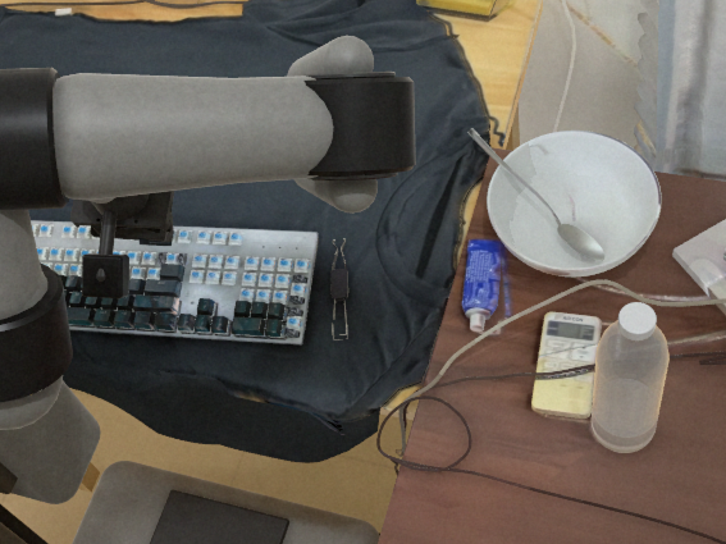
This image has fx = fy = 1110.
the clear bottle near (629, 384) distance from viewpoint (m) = 0.940
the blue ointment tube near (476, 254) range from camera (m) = 1.206
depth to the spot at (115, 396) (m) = 1.248
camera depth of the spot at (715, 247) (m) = 1.155
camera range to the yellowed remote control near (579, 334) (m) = 1.124
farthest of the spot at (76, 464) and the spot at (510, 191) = spot at (510, 191)
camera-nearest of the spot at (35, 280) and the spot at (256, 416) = spot at (35, 280)
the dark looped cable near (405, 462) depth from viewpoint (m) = 1.088
